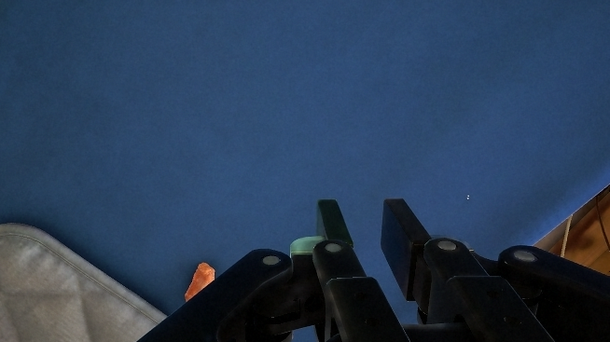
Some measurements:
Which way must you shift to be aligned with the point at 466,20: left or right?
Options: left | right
right
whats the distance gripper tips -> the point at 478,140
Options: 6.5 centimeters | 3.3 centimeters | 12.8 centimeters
12.8 centimeters
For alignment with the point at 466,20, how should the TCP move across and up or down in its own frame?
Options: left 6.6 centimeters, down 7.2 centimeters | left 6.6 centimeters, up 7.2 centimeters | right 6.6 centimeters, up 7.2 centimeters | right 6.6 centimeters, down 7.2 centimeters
right 6.6 centimeters, up 7.2 centimeters
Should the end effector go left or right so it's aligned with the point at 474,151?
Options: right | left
right
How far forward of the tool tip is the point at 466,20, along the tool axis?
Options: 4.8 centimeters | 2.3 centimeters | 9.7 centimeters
9.7 centimeters
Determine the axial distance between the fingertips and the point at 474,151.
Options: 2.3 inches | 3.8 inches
3.8 inches
